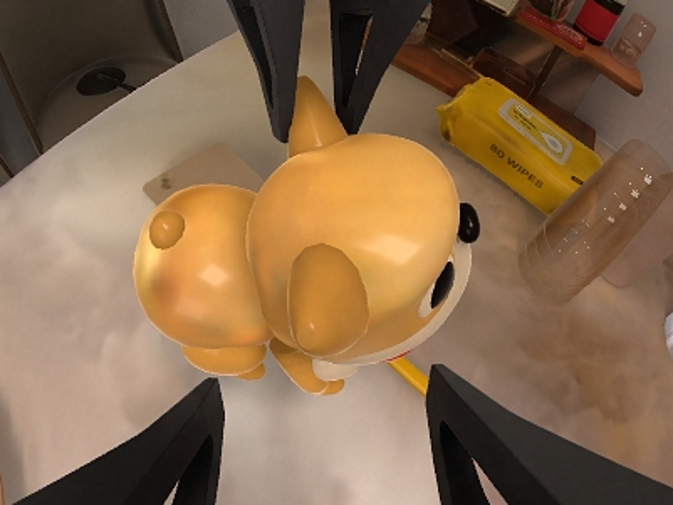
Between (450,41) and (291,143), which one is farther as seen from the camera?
(450,41)

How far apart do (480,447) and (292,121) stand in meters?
0.143

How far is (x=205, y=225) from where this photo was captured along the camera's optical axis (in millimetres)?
176

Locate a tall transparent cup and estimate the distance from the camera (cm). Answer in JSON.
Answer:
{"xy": [569, 232], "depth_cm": 36.1}

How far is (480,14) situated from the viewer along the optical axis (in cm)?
58.7

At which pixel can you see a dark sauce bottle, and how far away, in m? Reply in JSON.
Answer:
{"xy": [599, 0], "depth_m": 0.444}

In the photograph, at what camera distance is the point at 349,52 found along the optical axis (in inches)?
7.79

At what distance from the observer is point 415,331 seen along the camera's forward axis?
0.578 ft

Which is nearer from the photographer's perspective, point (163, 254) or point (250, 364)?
point (163, 254)

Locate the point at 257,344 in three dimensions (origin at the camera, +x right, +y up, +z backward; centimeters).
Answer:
(-3.4, -4.0, -18.8)

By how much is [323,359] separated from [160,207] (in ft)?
0.323

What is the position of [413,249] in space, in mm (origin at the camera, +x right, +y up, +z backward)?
(26, 1, -150)

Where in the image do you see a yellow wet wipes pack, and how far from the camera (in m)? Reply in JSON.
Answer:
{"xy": [534, 156], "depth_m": 0.447}

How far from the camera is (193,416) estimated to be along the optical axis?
0.085 meters

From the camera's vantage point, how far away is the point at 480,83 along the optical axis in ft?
1.641

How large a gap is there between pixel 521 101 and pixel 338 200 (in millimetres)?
445

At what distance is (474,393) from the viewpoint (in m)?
0.087

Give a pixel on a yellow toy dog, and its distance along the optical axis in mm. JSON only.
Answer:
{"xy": [353, 269], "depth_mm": 147}

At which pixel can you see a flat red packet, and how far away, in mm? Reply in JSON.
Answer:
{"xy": [526, 14], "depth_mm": 472}

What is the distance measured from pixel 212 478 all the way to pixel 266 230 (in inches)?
3.63

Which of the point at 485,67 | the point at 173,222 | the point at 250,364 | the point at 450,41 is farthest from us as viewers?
the point at 450,41

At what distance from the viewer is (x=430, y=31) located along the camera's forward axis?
0.650m
